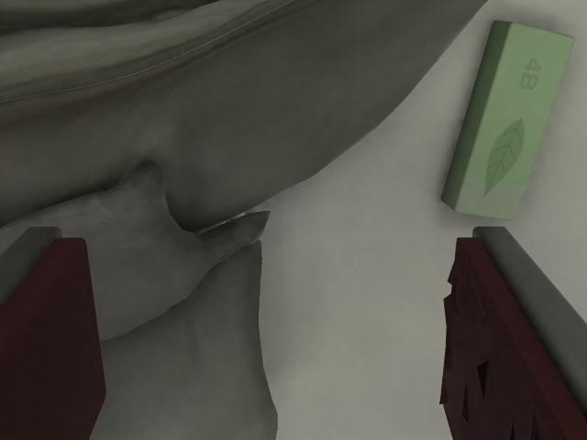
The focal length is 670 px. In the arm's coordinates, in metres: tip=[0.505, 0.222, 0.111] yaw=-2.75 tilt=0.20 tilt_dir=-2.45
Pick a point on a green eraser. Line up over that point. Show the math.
Green eraser: pixel (535, 77)
Going straight down, the gripper lands at: (217, 169)
Gap right in the picture ≈ 0.092 m
Gap up in the picture ≈ 0.010 m
Picture right, in the arm's axes = (cos(yaw), sin(yaw)) = (cos(-2.75), sin(-2.75)) = (-0.924, -0.382)
Picture up, in the arm's axes = (-sin(yaw), cos(yaw)) = (0.382, -0.924)
Move = gap right × picture right + gap up × picture up = 0.092 × (-0.924, -0.382) + 0.010 × (0.382, -0.924) = (-0.081, -0.044) m
Target = tip + move = (0.505, 0.222) + (-0.081, -0.044) = (0.424, 0.178) m
Length of the move = √((-0.081)² + (-0.044)²) = 0.092 m
Lined up before moving (within 0.02 m)? 0.092 ≥ 0.02, so no
